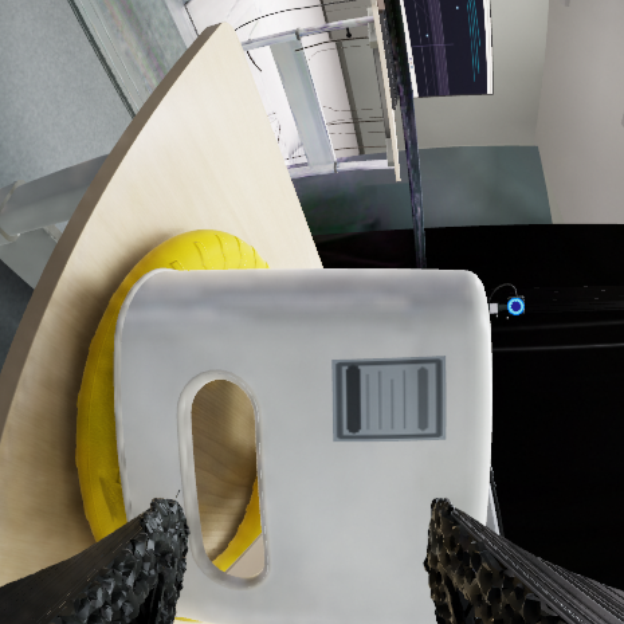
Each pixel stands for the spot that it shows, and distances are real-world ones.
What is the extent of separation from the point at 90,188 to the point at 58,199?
0.353 feet

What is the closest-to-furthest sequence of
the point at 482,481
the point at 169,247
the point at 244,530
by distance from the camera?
the point at 482,481 → the point at 169,247 → the point at 244,530

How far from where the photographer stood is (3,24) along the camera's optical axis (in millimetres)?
560

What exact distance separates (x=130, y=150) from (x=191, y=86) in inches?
4.04

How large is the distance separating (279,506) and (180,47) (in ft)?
5.29

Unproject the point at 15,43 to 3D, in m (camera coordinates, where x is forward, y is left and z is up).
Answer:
(0.608, 0.652, 0.582)

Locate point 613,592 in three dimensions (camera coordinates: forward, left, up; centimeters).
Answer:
(3.8, -4.2, -4.0)

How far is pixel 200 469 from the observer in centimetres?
28.6

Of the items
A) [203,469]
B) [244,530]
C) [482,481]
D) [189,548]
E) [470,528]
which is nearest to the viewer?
[470,528]

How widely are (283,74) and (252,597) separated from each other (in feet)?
6.08

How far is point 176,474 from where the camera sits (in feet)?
0.48

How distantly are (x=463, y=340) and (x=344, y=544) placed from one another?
8.3 cm

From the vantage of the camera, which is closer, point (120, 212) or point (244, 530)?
point (120, 212)

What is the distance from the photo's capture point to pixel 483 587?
0.182ft

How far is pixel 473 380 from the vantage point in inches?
5.00

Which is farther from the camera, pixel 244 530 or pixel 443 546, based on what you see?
pixel 244 530

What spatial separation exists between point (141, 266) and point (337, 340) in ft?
0.40

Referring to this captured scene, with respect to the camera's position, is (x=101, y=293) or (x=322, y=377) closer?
(x=322, y=377)

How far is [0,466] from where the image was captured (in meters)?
0.13

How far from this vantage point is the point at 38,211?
28.8 cm

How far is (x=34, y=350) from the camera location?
0.503 feet

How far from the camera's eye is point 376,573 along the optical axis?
0.424 feet

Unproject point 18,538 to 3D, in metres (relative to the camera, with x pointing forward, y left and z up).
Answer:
(0.127, 0.126, -0.096)
